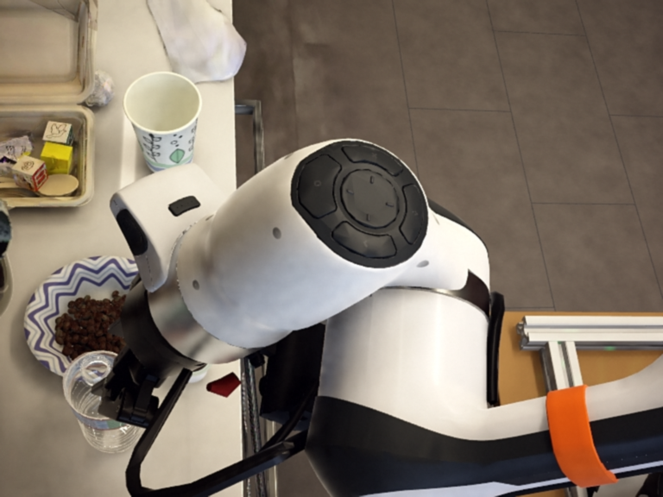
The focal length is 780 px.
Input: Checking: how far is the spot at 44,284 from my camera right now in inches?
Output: 33.7 inches, roughly.
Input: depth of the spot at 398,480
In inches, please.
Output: Its depth is about 15.2 inches.
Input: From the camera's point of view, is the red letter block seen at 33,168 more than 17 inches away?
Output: yes
